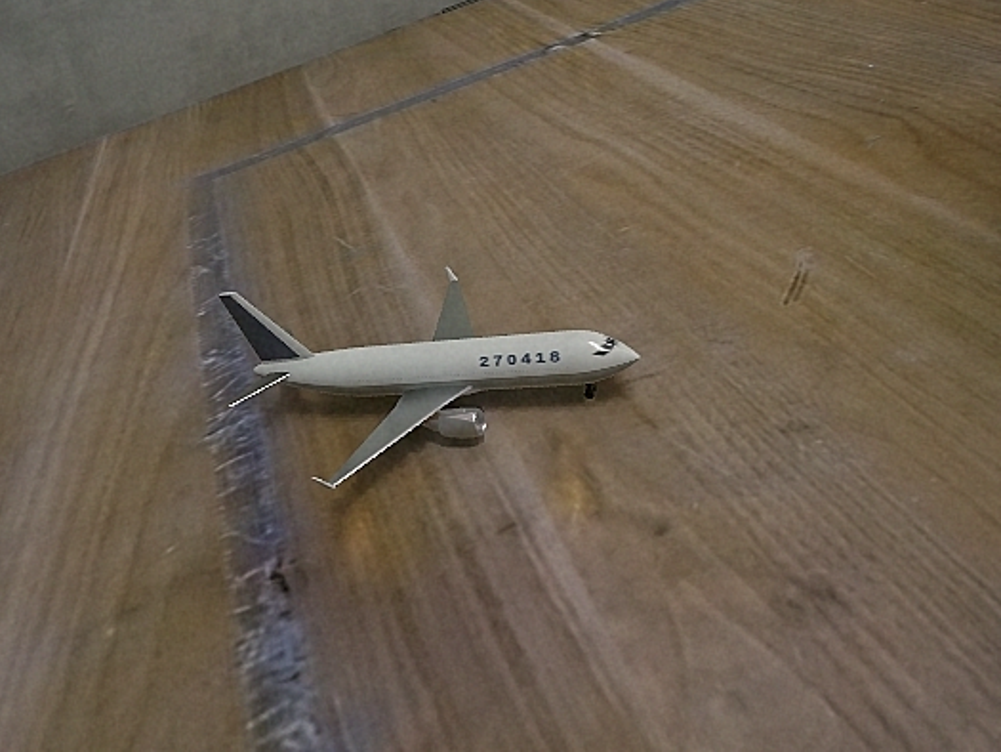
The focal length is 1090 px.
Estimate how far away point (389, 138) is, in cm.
65.9
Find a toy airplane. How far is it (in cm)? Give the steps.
Pixel: (481, 363)
Endpoints: (236, 395), (632, 350)
Apparent size = √((632 - 236)² + (395 - 350)²) = 399 px
Real size ≈ 13.8 cm
Distance from the camera = focal length · real size / apparent size = 1090 · 13.8 / 399 = 37.7 cm
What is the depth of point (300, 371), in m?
0.39
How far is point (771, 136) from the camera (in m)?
0.49
